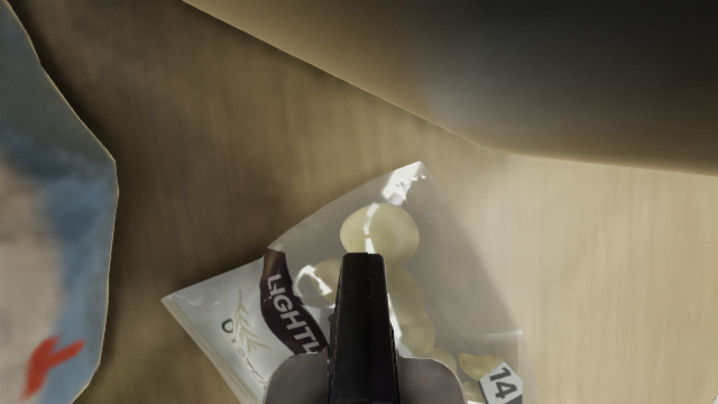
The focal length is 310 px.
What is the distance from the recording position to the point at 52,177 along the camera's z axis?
7.1 cm

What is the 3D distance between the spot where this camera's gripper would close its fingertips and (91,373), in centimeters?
8.8

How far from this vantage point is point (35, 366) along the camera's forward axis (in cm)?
7.5

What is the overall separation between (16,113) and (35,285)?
39 mm

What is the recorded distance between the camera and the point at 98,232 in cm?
8.1

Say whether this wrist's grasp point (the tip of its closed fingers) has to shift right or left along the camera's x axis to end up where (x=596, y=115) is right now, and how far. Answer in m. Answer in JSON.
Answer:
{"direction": "right", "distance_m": 0.021}

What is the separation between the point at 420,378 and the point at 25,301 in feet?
0.287

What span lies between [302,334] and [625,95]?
0.083 m

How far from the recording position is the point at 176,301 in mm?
96

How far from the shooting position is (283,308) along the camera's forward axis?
0.082 m

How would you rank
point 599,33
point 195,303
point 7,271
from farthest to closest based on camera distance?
point 195,303 > point 7,271 > point 599,33

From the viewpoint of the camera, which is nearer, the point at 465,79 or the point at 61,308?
the point at 465,79

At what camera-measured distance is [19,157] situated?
6.6 centimetres

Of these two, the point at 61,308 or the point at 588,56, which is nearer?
the point at 588,56

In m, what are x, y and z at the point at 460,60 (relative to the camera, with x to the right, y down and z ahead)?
(0.010, -0.014, 0.030)

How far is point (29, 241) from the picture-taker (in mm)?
68

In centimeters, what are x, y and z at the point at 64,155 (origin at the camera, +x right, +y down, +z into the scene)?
(-7.1, -1.1, 7.4)

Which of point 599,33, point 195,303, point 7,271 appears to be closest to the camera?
point 599,33

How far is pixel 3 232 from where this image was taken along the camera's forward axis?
0.207ft

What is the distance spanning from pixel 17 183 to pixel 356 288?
7.6 centimetres

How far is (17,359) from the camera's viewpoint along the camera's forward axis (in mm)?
70

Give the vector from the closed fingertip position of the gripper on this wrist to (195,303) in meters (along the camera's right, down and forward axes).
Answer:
(-0.052, 0.010, 0.010)

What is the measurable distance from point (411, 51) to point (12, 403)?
0.112 metres

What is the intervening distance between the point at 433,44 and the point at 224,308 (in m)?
0.092

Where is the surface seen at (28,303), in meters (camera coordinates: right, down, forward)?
(-0.075, 0.023, 0.069)

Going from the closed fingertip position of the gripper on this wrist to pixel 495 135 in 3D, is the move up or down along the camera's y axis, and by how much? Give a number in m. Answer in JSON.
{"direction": "up", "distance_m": 0.033}

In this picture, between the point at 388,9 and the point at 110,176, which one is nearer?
the point at 388,9
